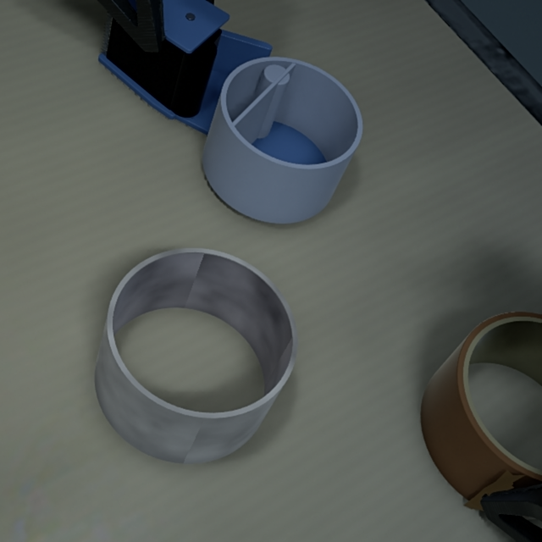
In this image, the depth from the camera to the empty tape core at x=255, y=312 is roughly 44.0 cm.
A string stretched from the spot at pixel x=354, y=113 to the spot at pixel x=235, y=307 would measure 12.1 cm.
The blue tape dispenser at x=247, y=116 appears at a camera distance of 47.5 cm.
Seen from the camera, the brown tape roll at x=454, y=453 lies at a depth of 43.2 cm.
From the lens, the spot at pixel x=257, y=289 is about 42.9 cm away.
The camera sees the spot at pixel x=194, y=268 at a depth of 43.1 cm.
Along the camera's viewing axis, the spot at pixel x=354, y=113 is 49.1 cm out.
